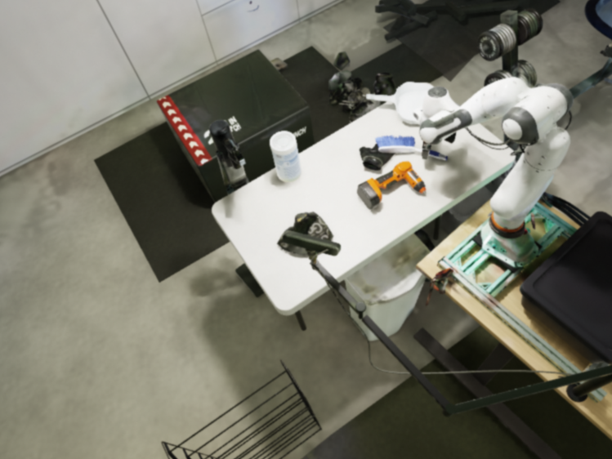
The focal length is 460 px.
<question>Distance, the stacked weight plates near <491, 40> to the orange drill near <404, 171> in m?</question>
<answer>Estimated: 0.73 meters.</answer>
<question>Please report the distance between the lens and pixel <574, 273>. (Unit: m)</question>
<answer>Looks like 1.64 meters.</answer>
<question>Guess how far the vacuum cleaner near <225, 145> is from the lens. (Unit: m)</question>
<answer>It's 1.79 meters away.</answer>
<question>Give me the depth of the orange drill near <404, 171>. (Unit: m)</question>
<answer>1.92 meters from the camera.</answer>
<question>ok so pixel <145, 211> and the stacked weight plates near <491, 40>, which one is further away from the camera in this shot</question>
<answer>Pixel <145, 211> is farther.</answer>
<question>Distance from the vacuum cleaner near <225, 145> to the wipes canister near <292, 167> in m?</question>
<answer>Somewhere around 0.31 meters.</answer>
